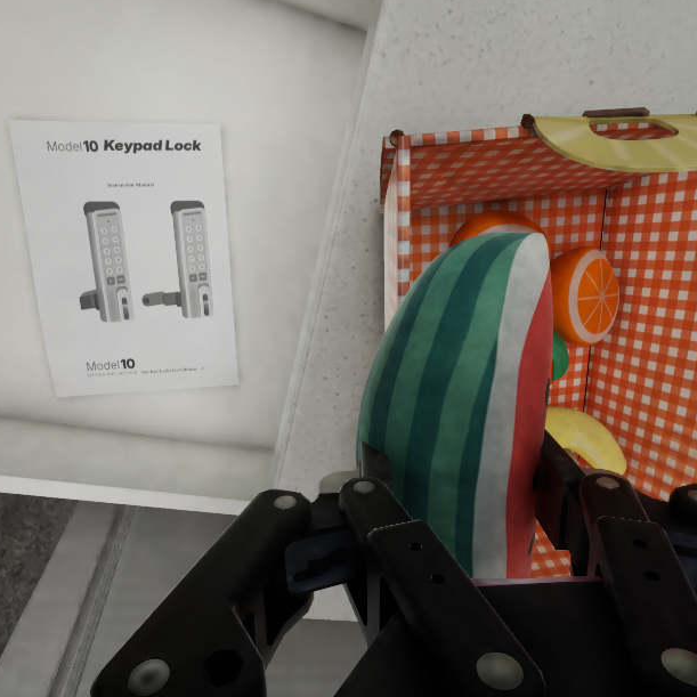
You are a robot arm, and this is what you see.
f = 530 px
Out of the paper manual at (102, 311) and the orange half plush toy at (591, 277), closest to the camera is the orange half plush toy.
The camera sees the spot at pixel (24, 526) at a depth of 1.22 m.
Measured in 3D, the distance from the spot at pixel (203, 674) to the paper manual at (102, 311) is 0.41 m.
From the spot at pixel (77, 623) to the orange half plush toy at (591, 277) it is 0.45 m.
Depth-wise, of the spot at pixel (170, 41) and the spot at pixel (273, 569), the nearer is the spot at pixel (273, 569).
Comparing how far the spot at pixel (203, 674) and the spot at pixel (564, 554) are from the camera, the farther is the spot at pixel (564, 554).
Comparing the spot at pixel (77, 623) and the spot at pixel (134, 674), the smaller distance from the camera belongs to the spot at pixel (134, 674).
